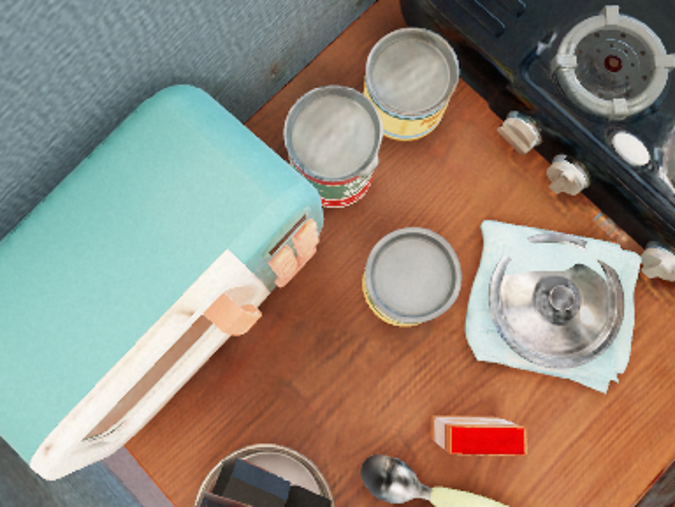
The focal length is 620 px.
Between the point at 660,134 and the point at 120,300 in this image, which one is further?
the point at 660,134

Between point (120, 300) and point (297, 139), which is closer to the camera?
point (120, 300)

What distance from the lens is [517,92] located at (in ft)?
1.51

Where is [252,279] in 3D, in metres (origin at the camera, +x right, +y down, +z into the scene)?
(-0.051, 0.015, 0.375)

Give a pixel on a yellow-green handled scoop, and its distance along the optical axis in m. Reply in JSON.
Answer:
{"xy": [391, 477], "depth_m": 0.441}

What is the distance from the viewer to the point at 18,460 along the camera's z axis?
484mm

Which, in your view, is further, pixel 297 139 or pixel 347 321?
pixel 347 321

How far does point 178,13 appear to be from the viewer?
336 millimetres

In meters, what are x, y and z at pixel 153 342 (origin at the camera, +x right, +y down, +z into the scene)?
(-0.095, 0.046, 0.320)

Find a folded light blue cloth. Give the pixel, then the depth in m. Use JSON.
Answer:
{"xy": [482, 330], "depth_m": 0.467}

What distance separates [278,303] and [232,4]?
0.21 meters

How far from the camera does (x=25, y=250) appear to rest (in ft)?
1.07

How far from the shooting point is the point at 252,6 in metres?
0.39

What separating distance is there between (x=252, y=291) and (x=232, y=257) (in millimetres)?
87

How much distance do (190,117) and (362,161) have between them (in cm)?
12.4

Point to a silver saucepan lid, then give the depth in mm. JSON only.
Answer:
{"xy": [580, 323], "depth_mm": 458}

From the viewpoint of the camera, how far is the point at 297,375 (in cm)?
46.6

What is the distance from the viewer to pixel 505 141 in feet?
1.64

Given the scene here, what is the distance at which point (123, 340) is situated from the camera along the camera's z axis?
32.0 centimetres

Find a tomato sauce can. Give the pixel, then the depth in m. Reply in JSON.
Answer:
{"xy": [329, 154], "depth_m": 0.418}

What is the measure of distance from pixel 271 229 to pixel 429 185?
0.20 meters
